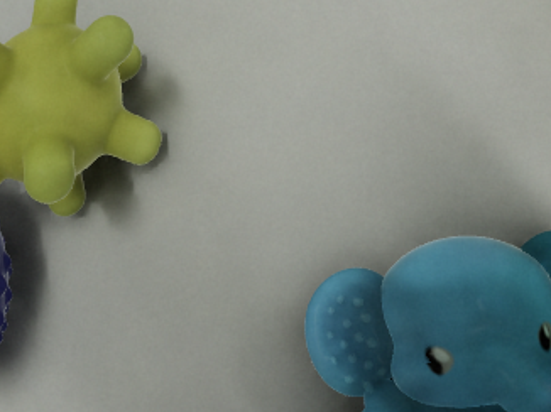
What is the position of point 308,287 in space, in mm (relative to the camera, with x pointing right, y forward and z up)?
(9, 134, -23)

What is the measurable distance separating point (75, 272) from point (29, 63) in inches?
2.94

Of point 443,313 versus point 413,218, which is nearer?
point 443,313

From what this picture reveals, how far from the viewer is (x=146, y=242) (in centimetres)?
15.2

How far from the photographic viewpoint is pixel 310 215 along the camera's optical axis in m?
0.14

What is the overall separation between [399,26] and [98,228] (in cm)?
11.9

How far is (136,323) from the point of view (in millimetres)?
149

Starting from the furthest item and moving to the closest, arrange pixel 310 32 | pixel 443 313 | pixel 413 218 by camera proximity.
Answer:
1. pixel 310 32
2. pixel 413 218
3. pixel 443 313

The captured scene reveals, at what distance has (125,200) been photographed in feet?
0.52

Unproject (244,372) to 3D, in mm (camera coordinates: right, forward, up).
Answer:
(-11, 135, -48)

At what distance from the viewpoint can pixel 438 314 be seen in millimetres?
89

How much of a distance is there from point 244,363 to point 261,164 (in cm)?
6.0

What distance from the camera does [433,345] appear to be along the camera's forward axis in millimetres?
90

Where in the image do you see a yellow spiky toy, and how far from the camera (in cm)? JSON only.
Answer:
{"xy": [32, 80], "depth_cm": 11.5}

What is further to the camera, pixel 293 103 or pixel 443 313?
pixel 293 103

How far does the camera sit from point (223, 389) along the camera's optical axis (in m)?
0.14

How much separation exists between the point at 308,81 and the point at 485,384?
0.339 feet

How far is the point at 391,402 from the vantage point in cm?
10.2
